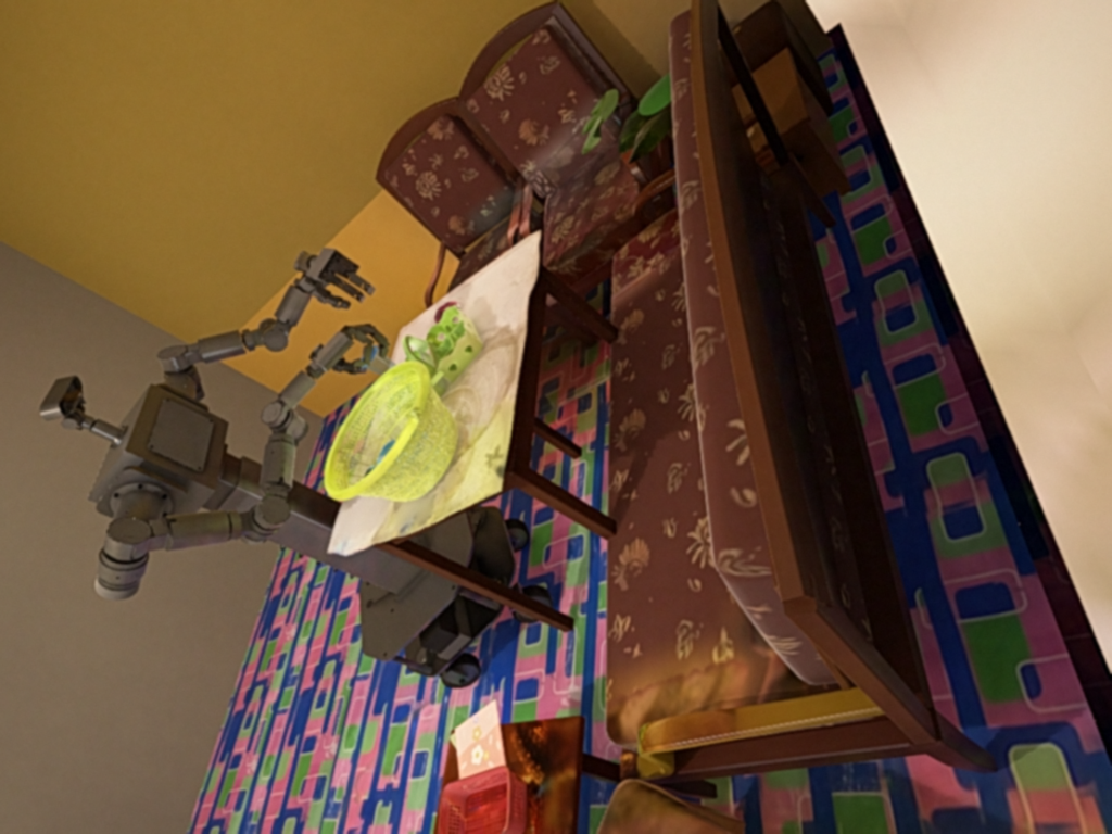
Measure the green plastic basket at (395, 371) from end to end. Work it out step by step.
Physical size ≈ 27.9 cm
Endpoints: (358, 495), (435, 392)
Size in the image = √((435 - 358)² + (495 - 392)²) = 129 px
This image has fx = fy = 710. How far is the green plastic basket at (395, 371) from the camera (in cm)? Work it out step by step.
Distance = focal length × physical size / size in the image = 710 × 27.9 / 129 = 153.6 cm
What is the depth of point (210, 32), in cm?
286.4
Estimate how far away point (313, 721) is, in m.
3.059
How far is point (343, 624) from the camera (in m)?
3.285
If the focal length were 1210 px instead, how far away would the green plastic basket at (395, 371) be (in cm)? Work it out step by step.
Distance = focal length × physical size / size in the image = 1210 × 27.9 / 129 = 261.7 cm
